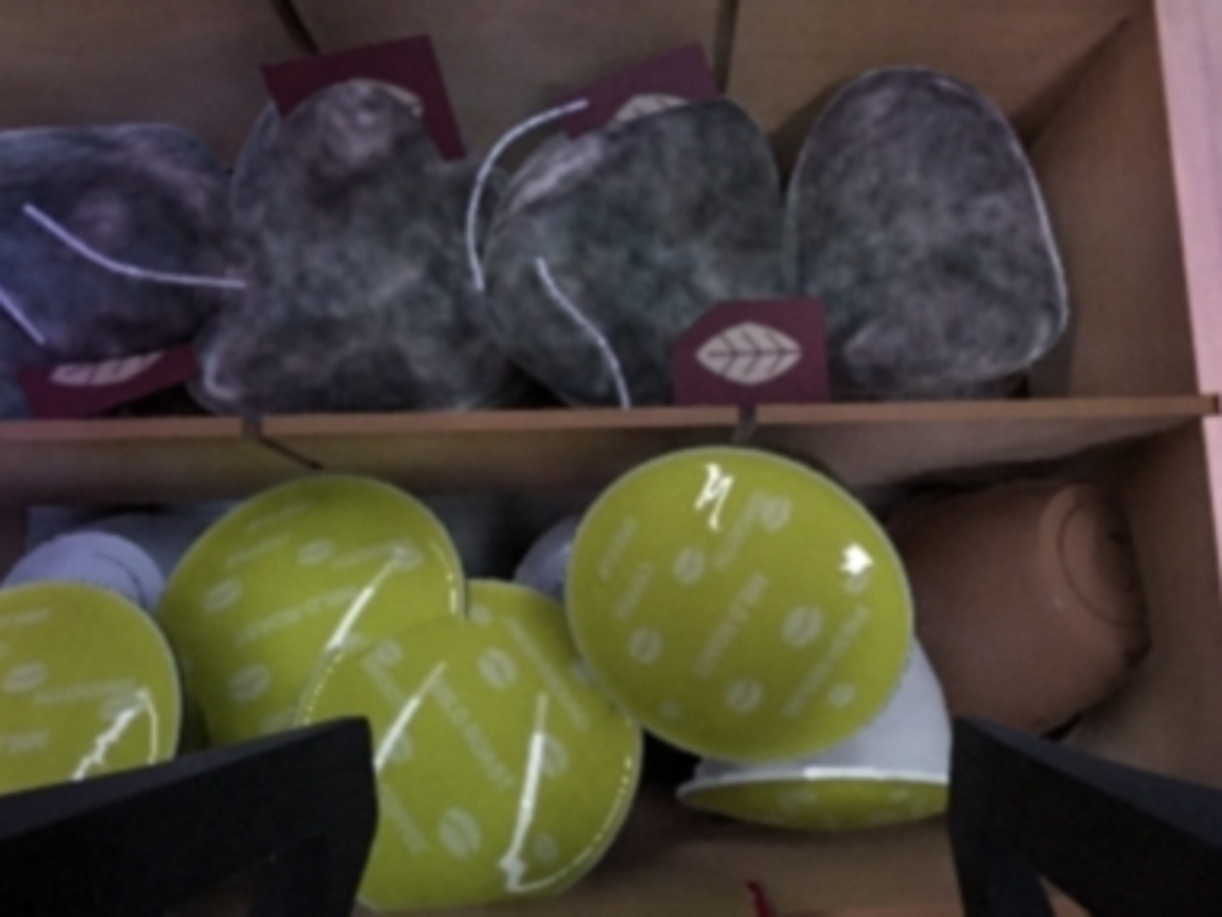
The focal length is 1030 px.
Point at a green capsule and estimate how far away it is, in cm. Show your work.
Location: (736, 581)
Endpoints: (566, 603), (913, 603)
Size in pixels = 913 − 566 = 347 px
Real size ≈ 5.3 cm
Depth = focal length × real size / size in pixels = 1030 × 5.3 / 347 = 15.7 cm
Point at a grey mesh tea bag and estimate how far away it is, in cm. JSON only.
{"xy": [580, 294], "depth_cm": 16.2}
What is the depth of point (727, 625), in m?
0.15
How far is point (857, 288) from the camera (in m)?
0.18
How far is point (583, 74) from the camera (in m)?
0.18
